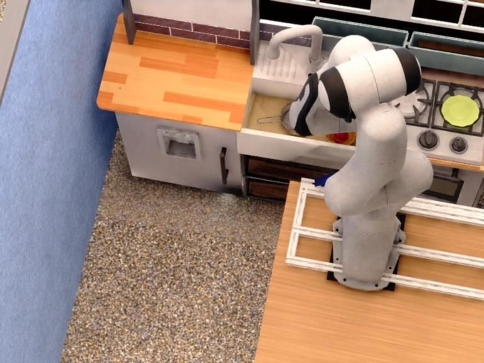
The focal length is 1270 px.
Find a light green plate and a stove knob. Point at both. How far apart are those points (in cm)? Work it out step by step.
Light green plate: pixel (467, 113), depth ≈ 331.1 cm
Stove knob: pixel (425, 139), depth ≈ 330.1 cm
Difference across the image ≈ 13.1 cm
Depth difference = 331.1 − 330.1 = 1.0 cm
Total distance = √(difference across the image² + depth difference²) = √(13.1² + 1.0²) = 13.1 cm
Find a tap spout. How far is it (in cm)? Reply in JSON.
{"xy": [275, 50], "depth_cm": 322.5}
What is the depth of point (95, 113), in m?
3.56
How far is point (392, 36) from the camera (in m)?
3.29
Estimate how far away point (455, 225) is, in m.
3.24
